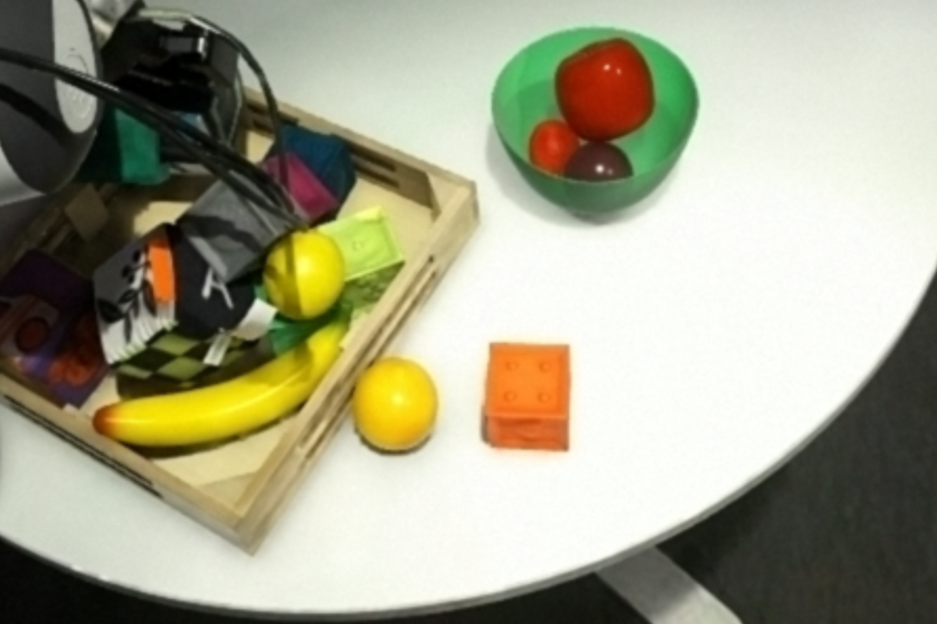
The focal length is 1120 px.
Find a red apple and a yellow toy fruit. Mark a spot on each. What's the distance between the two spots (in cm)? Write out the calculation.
Red apple: pixel (589, 82), depth ~ 82.5 cm
Yellow toy fruit: pixel (404, 404), depth ~ 73.1 cm
Gap in the image plane ~ 25.7 cm
Depth gap = 82.5 - 73.1 = 9.4 cm
Distance = sqrt(gap in the image plane**2 + depth gap**2) = sqrt(25.7**2 + 9.4**2) = 27.4 cm
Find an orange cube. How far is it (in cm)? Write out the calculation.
Position in the image: (538, 375)
Edges: (526, 449), (530, 342)
Apparent span = sqrt((530 - 526)**2 + (449 - 342)**2) = 107 px
Physical span ~ 7.4 cm
Distance = focal length * physical span / apparent span = 1120 * 7.4 / 107 = 77.5 cm
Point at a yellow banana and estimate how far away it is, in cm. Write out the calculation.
Position in the image: (246, 412)
Edges: (124, 441), (337, 346)
Apparent span = sqrt((337 - 124)**2 + (441 - 346)**2) = 233 px
Physical span ~ 15.2 cm
Distance = focal length * physical span / apparent span = 1120 * 15.2 / 233 = 73.1 cm
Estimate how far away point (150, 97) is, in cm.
79.1
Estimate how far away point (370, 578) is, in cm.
71.9
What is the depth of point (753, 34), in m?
0.964
